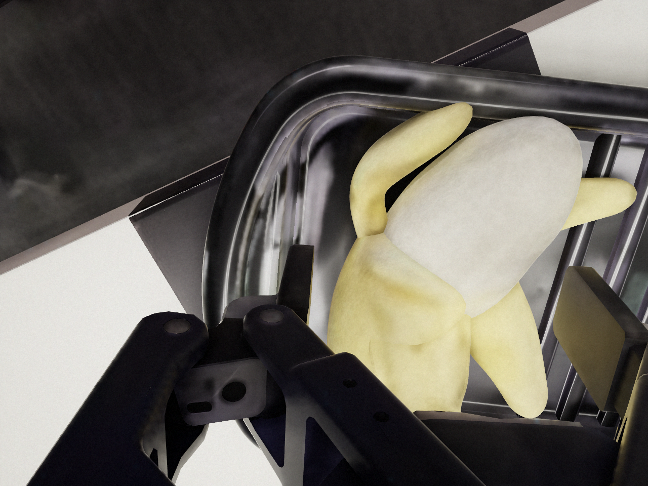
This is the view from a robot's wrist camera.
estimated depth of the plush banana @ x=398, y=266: 17.1cm.
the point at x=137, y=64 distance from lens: 94.5cm.
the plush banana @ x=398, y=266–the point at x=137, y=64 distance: 88.8cm.
